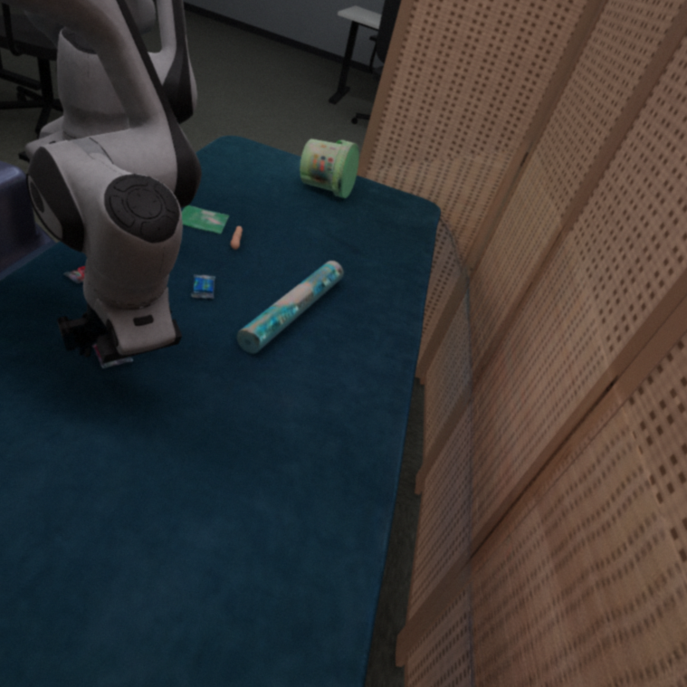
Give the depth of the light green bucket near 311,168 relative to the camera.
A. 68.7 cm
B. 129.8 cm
B.
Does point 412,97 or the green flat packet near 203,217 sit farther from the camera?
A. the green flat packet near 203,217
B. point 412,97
B.
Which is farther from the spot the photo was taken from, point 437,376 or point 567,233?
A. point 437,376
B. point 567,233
A.
